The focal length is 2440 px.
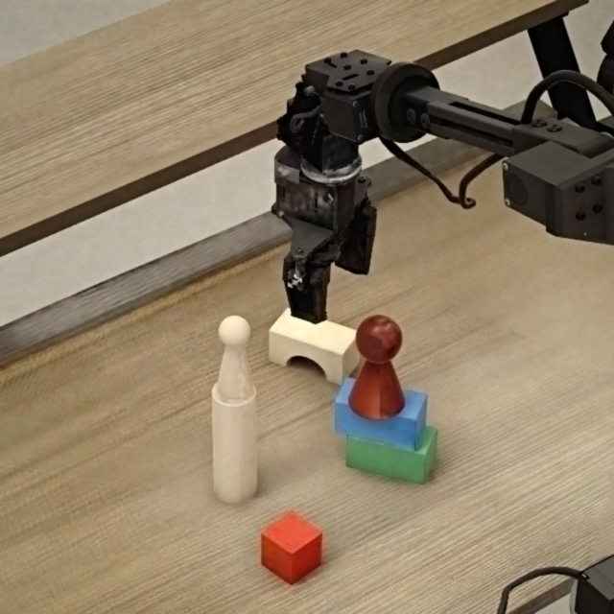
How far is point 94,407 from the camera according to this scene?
174.5cm

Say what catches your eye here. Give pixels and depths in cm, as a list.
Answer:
- green rectangular block (394, 456): 167.6 cm
- red cube (290, 554): 159.2 cm

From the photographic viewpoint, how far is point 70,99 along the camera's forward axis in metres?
1.809

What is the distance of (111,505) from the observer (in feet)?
5.470

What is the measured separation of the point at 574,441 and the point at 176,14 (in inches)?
18.44

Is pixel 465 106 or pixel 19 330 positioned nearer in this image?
pixel 465 106

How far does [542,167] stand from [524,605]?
0.390m

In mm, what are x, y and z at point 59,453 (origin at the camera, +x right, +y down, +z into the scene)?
(-173, 102, 1707)

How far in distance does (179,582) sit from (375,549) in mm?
134

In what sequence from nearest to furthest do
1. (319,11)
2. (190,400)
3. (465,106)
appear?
1. (465,106)
2. (190,400)
3. (319,11)

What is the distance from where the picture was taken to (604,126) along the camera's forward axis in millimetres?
1359

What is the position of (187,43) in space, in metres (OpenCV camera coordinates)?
(-0.091, -0.201, 1.868)

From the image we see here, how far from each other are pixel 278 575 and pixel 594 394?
292 mm

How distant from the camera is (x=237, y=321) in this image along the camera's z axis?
1586 mm

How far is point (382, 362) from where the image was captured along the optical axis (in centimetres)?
162.3

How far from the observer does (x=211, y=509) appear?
1665 mm

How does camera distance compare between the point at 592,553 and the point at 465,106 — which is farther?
the point at 592,553

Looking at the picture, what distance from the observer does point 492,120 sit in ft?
4.641
